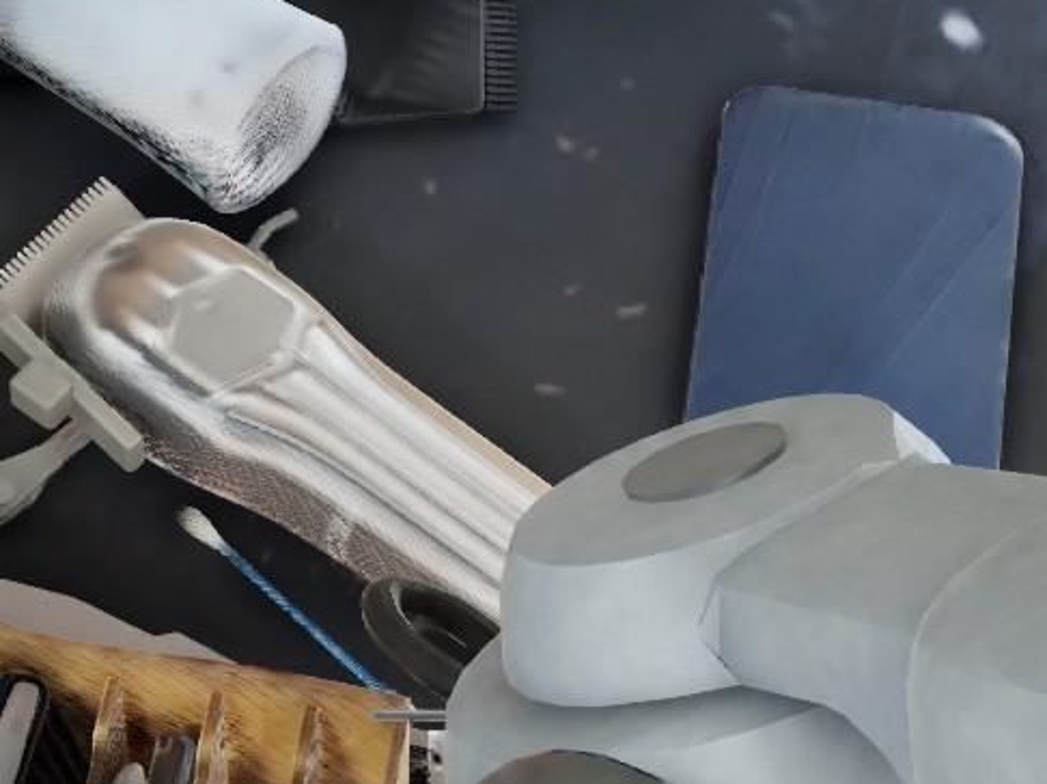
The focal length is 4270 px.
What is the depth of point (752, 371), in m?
1.048
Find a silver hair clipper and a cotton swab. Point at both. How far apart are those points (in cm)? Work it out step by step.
Silver hair clipper: pixel (173, 315), depth: about 99.8 cm
Cotton swab: pixel (186, 518), depth: about 101.8 cm
Difference across the image: about 4.8 cm
Depth difference = 101.8 - 99.8 = 2.0 cm
Straight-line distance = sqrt(difference across the image^2 + depth difference^2) = sqrt(4.8^2 + 2.0^2) = 5.2 cm
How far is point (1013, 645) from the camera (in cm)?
45.5
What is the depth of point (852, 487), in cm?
52.9
